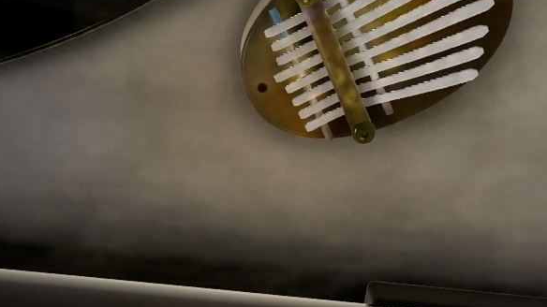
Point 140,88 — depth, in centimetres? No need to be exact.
22 centimetres.
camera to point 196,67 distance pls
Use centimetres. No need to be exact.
22 centimetres.
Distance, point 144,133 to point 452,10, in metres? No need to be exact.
0.09 metres.
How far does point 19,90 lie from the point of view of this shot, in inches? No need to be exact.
9 inches.
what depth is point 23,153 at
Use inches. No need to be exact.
9 inches.
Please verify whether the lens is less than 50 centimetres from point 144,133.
Yes.
